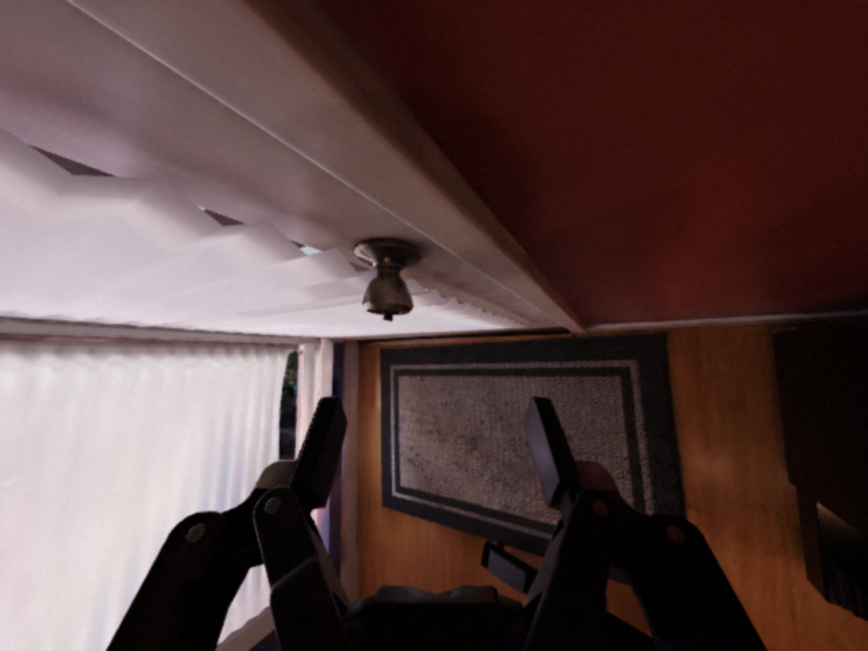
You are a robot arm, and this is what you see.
Measured along the approach axis, the fingertips are short of the point at (107, 79) by five centimetres.
Of the point at (87, 19) and the point at (460, 227), the one the claw is nearest to is the point at (460, 227).
The horizontal offset in the image from the tool tip to the point at (107, 79) is twelve centimetres left.
